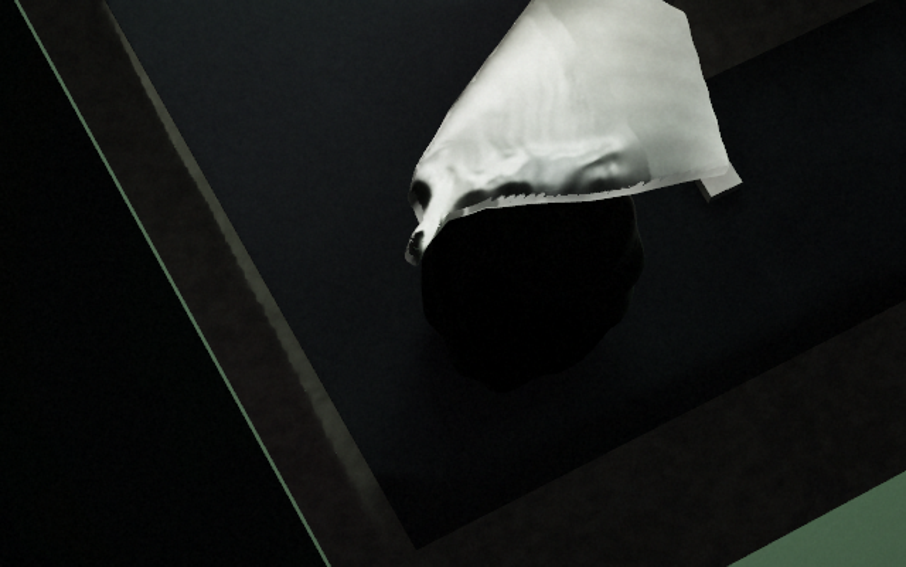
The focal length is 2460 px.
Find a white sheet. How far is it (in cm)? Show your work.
Pixel: (615, 75)
Endpoints: (427, 146), (700, 65)
Span in the image = sqrt((700 - 427)^2 + (146 - 65)^2) = 285 px
Real span ≈ 41.7 cm
Distance = focal length * real span / span in the image = 2460 * 41.7 / 285 = 359.9 cm
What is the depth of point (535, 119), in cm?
349.1
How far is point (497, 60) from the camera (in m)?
3.522
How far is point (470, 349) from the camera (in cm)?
374.5
